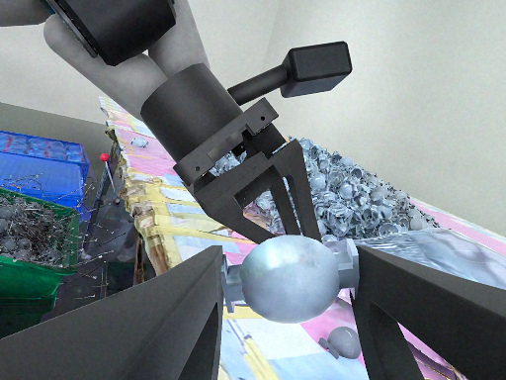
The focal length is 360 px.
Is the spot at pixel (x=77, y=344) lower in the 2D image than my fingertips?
Yes.
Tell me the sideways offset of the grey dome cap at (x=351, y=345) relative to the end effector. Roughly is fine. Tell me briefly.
6 cm to the right.
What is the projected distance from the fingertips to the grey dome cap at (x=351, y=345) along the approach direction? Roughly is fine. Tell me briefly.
About 11 cm, forward only.
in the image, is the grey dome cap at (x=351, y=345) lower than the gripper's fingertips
Yes.
